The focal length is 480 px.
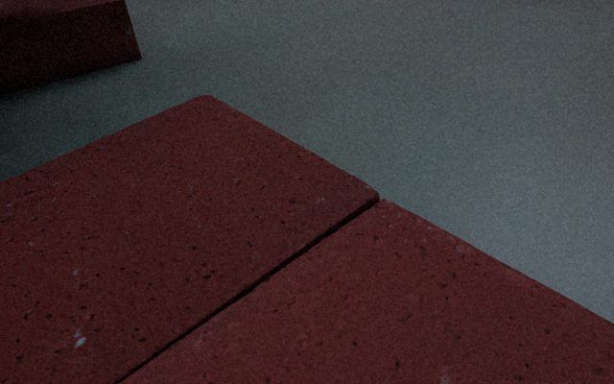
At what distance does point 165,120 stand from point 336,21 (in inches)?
10.66

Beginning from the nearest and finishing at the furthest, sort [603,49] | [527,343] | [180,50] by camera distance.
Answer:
[527,343] → [603,49] → [180,50]

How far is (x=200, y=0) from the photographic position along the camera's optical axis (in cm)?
53.0

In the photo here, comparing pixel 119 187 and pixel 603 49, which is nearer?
pixel 119 187

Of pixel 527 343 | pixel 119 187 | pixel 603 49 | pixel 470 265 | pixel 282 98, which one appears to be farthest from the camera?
pixel 603 49

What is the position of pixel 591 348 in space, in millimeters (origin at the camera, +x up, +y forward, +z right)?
(-40, 122, 72)

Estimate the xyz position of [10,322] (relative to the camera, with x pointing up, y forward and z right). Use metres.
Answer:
(-0.038, 0.143, -0.088)

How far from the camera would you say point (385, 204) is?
171 millimetres

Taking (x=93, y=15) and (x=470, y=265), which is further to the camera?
(x=93, y=15)

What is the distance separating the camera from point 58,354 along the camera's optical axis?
0.436 ft

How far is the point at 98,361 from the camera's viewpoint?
130mm

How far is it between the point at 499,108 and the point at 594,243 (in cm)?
12.2

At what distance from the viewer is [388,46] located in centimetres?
39.8

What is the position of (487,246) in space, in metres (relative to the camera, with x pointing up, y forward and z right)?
(-0.025, 0.219, 0.082)

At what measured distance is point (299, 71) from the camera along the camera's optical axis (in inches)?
14.71

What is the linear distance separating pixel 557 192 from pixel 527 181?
0.015 m

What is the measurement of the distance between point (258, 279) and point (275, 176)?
0.052 meters

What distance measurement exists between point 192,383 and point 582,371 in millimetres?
97

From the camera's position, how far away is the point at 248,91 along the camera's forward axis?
35.4cm

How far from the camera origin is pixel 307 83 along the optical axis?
35.8cm

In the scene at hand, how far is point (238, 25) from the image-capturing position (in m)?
0.461

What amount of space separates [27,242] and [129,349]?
6.7 cm

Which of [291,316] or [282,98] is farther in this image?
[282,98]
